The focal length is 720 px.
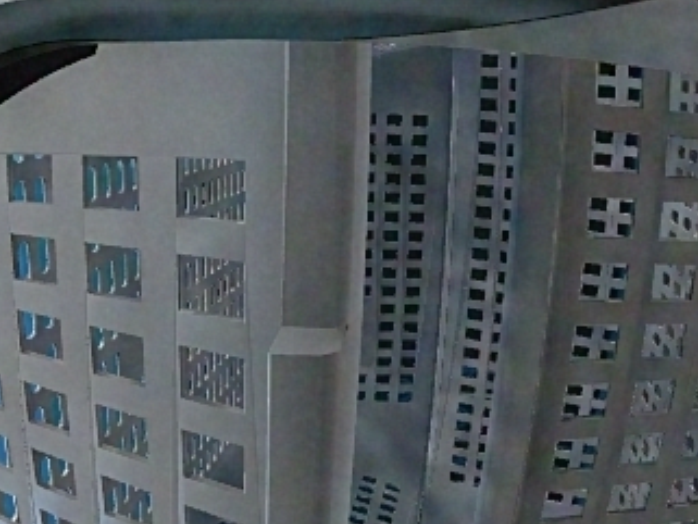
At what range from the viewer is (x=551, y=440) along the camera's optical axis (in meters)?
0.119

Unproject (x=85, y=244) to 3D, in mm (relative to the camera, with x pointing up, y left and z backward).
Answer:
(2, 31, -82)

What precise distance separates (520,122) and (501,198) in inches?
9.96

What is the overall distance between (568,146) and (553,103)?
0.015 m

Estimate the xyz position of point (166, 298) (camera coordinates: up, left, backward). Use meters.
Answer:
(-0.004, 0.020, -0.078)

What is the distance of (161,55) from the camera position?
2.86 inches

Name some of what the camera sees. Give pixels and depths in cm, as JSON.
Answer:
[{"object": "white basket", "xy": [296, 248], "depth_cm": 5.8}]

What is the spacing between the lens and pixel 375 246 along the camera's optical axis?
0.396 metres

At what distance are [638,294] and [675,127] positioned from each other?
0.028 m

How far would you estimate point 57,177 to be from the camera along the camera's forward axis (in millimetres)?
82

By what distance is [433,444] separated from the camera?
38.7 centimetres

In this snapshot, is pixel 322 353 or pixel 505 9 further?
pixel 322 353

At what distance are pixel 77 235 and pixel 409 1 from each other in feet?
0.241

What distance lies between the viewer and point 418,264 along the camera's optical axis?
400mm

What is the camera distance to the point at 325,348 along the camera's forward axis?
0.057 metres

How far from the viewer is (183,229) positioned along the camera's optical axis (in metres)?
0.076
